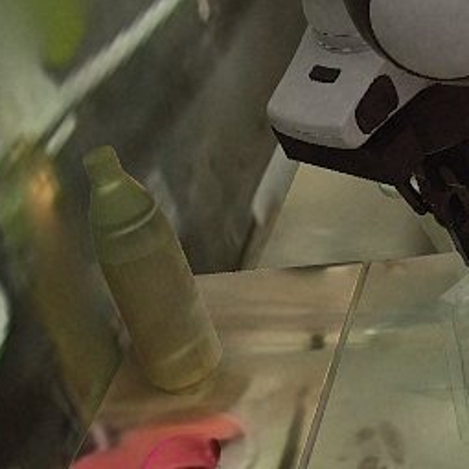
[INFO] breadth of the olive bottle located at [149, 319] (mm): 70
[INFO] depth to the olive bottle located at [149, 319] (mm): 1184
